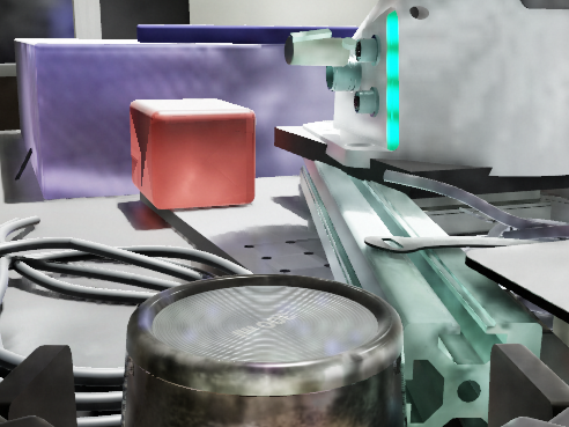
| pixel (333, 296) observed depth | 176 mm |
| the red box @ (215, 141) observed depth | 532 mm |
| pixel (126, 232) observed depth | 516 mm |
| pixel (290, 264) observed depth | 409 mm |
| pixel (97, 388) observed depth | 263 mm |
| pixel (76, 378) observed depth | 260 mm |
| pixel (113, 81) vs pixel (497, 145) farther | pixel (113, 81) |
